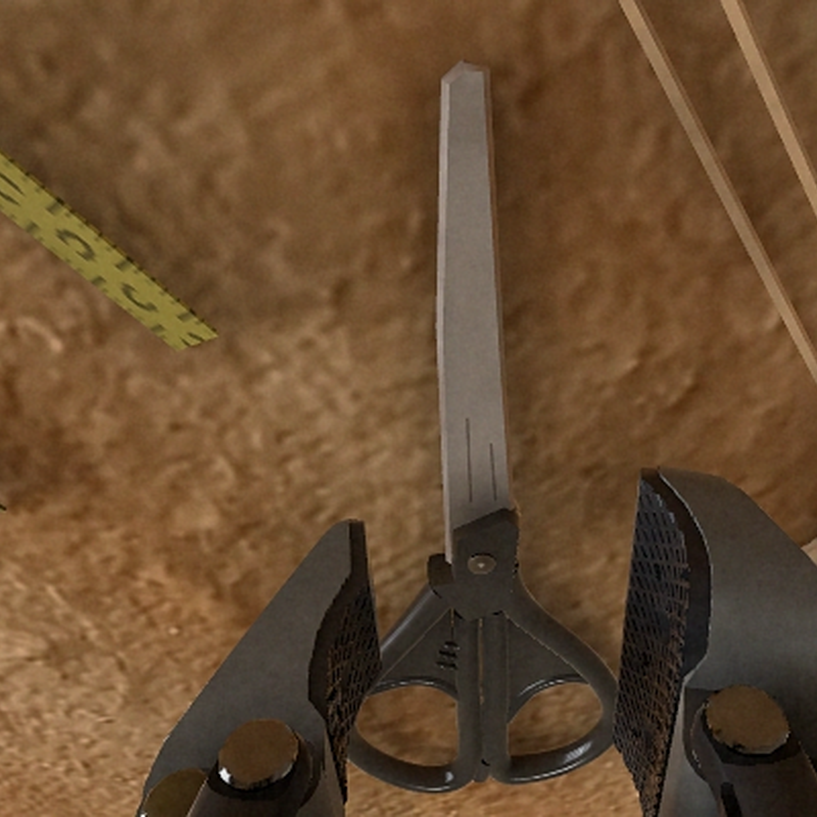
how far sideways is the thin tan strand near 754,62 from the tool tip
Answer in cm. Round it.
From here, 3 cm right.

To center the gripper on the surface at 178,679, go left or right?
Left for the surface at 178,679.

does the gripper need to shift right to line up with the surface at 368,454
Nope

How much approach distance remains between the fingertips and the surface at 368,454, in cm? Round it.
1 cm ahead.

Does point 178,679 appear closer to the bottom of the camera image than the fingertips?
Yep.

